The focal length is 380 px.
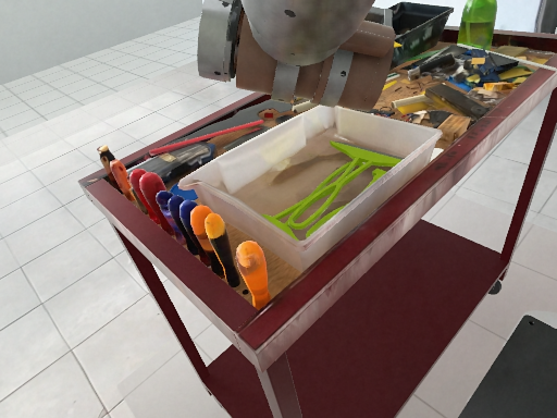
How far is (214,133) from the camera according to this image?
747 mm

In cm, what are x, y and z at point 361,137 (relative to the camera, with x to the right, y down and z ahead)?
(15.2, -13.0, 68.9)

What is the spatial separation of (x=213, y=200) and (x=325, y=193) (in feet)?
0.561

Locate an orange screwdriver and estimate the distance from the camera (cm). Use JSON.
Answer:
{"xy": [254, 267], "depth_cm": 38.3}

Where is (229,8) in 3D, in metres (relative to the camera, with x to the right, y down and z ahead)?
(-0.034, -0.140, 0.264)

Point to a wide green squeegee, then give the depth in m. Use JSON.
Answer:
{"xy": [383, 159], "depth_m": 0.618}

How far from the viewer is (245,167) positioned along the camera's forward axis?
63.6 cm

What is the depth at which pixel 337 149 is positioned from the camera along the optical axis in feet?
2.212

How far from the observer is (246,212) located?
0.473 metres

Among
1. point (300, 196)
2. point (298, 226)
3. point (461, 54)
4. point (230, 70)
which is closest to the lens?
point (230, 70)

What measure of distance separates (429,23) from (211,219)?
0.839 meters

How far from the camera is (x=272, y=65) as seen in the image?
272mm

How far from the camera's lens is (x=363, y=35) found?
0.252 meters

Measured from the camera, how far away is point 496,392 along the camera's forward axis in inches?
30.50

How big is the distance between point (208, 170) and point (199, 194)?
1.63 inches

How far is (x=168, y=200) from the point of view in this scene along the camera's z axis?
0.500 meters

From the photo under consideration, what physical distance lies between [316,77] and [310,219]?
0.909ft

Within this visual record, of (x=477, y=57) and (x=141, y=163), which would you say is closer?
(x=141, y=163)

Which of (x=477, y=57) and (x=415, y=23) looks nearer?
(x=477, y=57)
